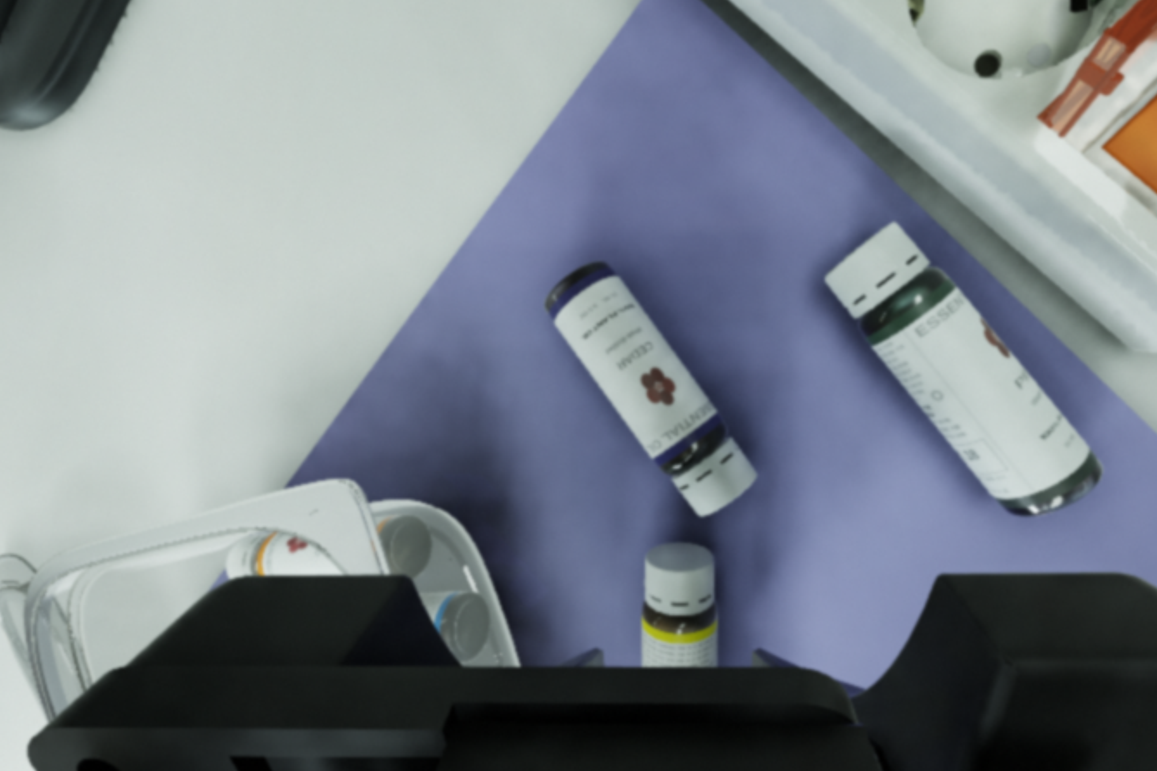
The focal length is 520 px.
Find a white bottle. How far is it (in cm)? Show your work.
Pixel: (670, 431)
Endpoints: (568, 275), (702, 459)
Apparent size = √((702 - 568)² + (459 - 275)²) = 228 px
Real size ≈ 6.3 cm
Distance from the camera = focal length · real size / apparent size = 520 · 6.3 / 228 = 14.4 cm
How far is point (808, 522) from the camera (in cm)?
16.1
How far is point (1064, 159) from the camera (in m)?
0.099
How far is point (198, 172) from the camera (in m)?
0.205
